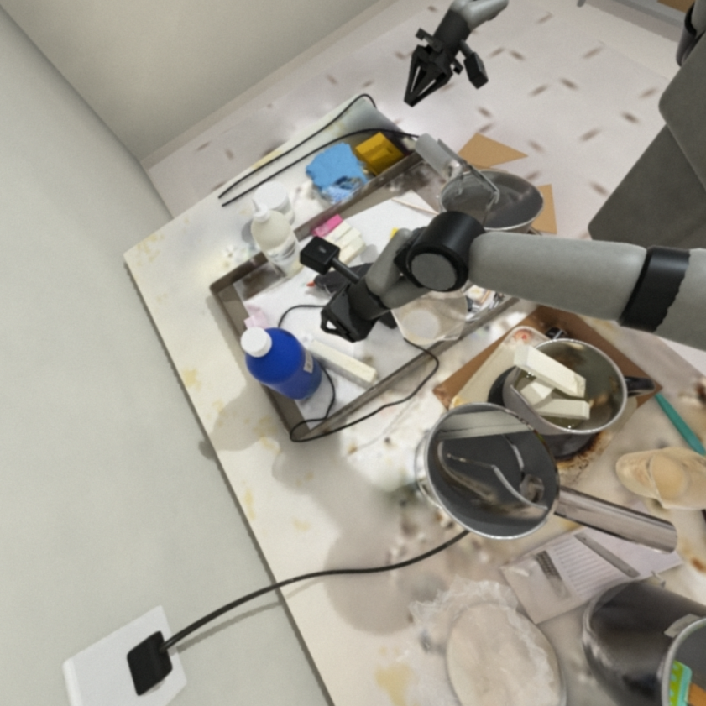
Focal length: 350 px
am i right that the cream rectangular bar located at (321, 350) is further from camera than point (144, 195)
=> No
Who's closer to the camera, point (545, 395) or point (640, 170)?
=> Point (545, 395)
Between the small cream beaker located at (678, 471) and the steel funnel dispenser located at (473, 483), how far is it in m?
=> 0.293 meters
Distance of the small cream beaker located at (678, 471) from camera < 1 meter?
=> Yes
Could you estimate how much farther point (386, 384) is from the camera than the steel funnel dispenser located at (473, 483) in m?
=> 0.151 meters
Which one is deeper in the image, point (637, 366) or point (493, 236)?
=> Point (637, 366)
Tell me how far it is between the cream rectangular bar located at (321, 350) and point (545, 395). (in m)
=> 0.376 meters
